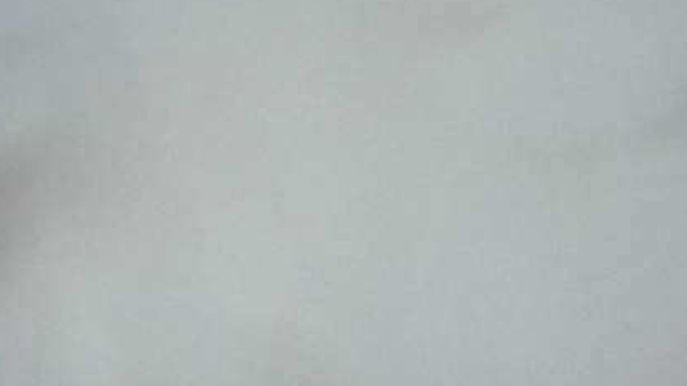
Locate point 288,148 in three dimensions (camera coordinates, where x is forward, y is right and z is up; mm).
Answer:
(288, -25, 20)

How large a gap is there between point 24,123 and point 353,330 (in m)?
0.181

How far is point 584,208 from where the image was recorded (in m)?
0.283

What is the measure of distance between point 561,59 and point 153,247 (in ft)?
0.704

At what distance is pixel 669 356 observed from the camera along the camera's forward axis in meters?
0.257

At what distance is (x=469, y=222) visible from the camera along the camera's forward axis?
0.277 meters

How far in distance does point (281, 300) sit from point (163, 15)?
163mm

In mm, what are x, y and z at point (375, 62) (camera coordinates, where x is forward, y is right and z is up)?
(311, 15, 65)

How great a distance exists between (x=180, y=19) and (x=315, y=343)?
0.179 metres

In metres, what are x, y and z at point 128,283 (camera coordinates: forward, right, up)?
(0.257, -0.089, -0.038)

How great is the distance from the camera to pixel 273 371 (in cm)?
24.6

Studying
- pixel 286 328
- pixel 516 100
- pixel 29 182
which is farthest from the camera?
pixel 516 100

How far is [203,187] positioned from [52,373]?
3.79 inches

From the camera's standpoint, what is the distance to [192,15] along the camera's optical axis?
319 millimetres

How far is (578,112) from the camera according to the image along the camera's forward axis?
0.304 meters

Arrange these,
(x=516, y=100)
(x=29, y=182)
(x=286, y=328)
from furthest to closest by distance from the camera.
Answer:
(x=516, y=100) > (x=29, y=182) > (x=286, y=328)

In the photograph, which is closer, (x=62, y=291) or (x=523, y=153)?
(x=62, y=291)

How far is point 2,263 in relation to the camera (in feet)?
0.847

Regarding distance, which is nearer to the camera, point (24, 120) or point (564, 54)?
point (24, 120)

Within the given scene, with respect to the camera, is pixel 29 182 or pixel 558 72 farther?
pixel 558 72

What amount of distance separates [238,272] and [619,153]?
17.9cm

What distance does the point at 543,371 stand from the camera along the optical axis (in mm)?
252

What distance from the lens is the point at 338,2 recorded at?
327mm
